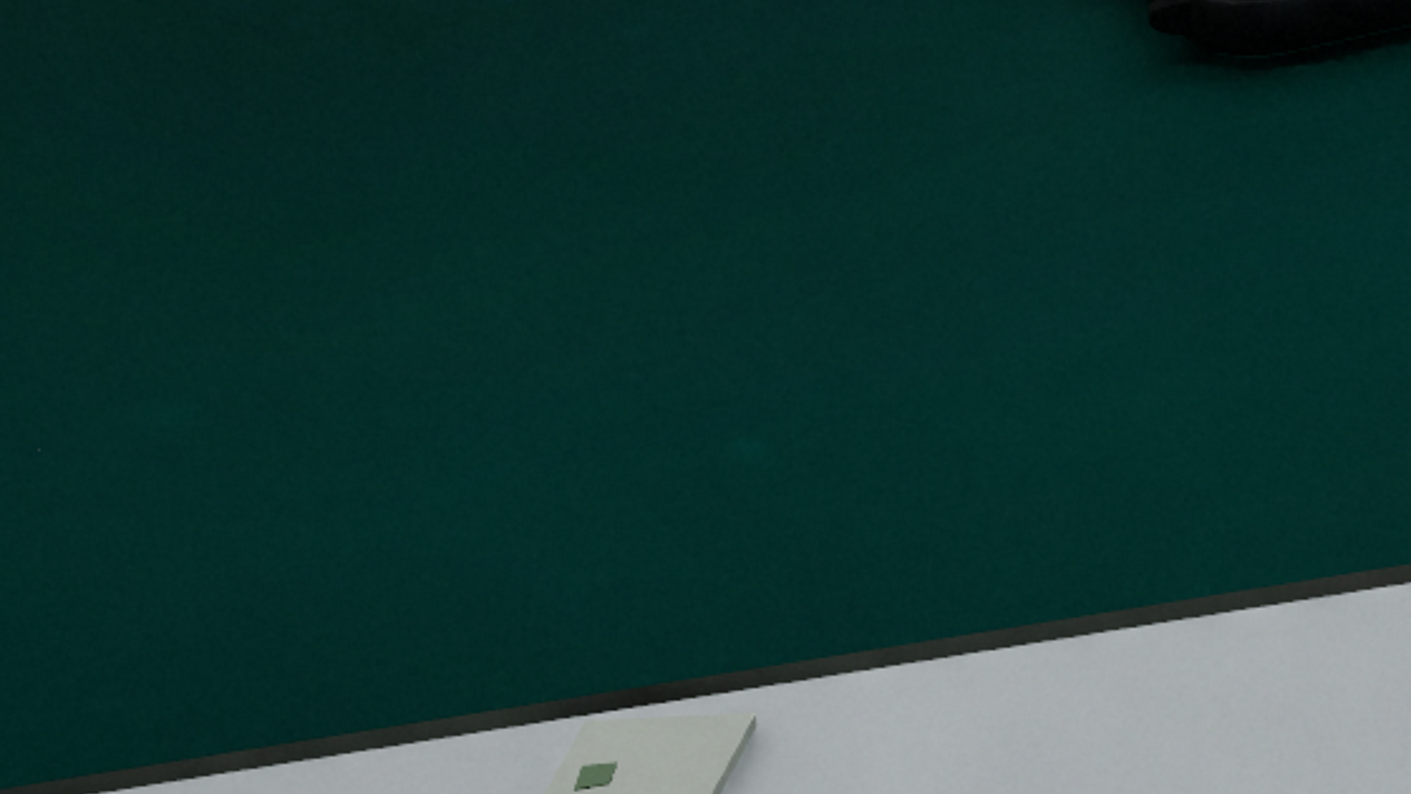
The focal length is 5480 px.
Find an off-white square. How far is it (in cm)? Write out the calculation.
Pixel: (676, 772)
Endpoints: (557, 770), (733, 770)
Span in pixels = 733 - 557 = 176 px
Physical span ~ 1.6 cm
Distance = focal length * physical span / span in pixels = 5480 * 1.6 / 176 = 49.8 cm
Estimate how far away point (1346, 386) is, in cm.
55.7
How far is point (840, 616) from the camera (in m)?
0.524
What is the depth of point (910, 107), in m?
0.619
